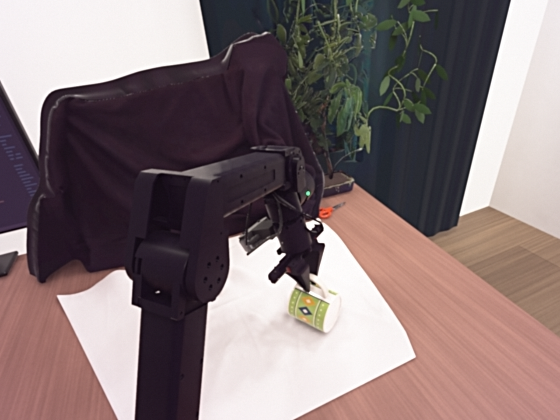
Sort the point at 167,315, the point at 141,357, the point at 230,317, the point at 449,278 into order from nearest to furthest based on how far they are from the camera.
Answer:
the point at 167,315 → the point at 141,357 → the point at 230,317 → the point at 449,278

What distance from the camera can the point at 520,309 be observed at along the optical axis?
628 millimetres

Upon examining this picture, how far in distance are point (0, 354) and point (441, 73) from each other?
4.904ft

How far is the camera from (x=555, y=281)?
5.367ft

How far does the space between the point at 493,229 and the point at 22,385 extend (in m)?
2.391

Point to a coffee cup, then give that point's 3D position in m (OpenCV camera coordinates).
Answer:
(325, 303), at (0.084, 0.174, 0.583)

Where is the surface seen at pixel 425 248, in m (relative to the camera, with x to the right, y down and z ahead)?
(0.378, 0.099, 0.815)

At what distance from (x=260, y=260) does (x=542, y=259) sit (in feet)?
5.956

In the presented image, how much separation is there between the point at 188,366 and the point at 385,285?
0.525 metres

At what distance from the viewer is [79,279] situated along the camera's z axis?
827 millimetres

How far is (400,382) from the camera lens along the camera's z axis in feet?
1.722

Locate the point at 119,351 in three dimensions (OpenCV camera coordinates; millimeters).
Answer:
(-319, 280, 623)

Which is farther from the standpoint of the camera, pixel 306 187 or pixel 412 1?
pixel 412 1

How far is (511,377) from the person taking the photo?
1.693 ft

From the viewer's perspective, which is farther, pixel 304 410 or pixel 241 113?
pixel 241 113

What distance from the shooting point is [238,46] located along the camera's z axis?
0.742m

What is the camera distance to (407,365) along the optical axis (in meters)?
0.548

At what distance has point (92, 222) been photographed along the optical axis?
0.794 m
